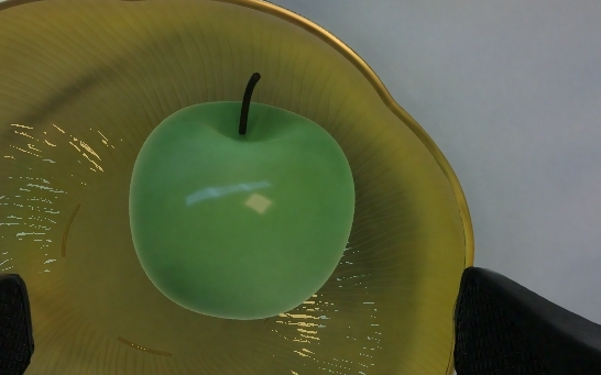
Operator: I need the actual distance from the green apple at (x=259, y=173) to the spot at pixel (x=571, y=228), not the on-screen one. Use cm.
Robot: About 16.8 cm.
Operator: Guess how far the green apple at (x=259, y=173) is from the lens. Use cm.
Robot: About 15.5 cm.
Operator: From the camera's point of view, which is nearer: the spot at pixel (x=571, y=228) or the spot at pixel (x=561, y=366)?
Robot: The spot at pixel (x=561, y=366).
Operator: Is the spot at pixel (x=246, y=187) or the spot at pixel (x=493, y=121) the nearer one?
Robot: The spot at pixel (x=246, y=187).
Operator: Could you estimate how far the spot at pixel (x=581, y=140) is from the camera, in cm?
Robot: About 23.7 cm.
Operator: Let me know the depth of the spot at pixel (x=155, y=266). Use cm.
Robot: About 16.7 cm.
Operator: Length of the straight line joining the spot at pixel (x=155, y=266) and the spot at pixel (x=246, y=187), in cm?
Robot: About 4.0 cm.
